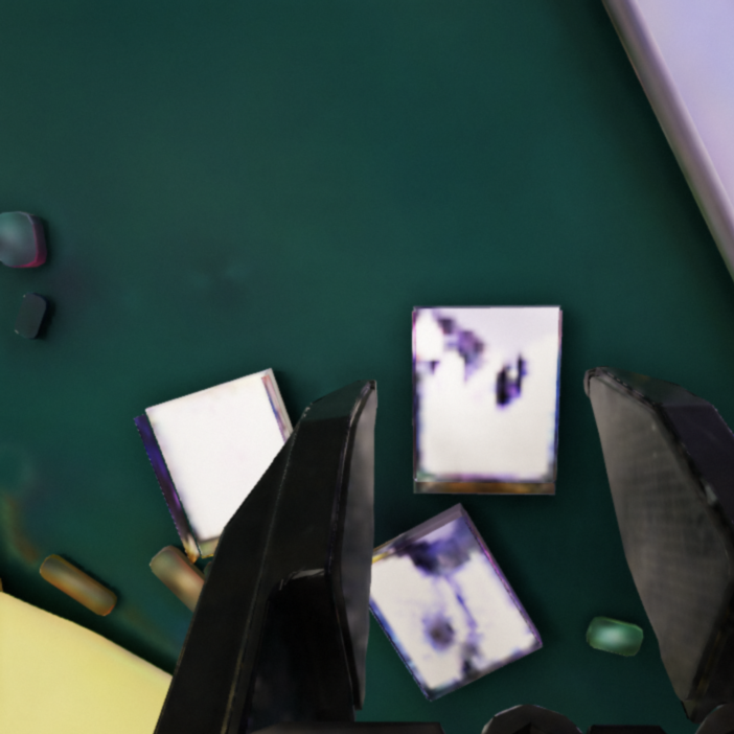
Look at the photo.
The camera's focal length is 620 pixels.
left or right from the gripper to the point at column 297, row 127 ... left
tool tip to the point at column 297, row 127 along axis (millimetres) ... 33
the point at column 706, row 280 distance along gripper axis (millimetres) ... 18
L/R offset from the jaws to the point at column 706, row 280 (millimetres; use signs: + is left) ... -43
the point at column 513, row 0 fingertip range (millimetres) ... 68
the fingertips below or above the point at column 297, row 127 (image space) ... below
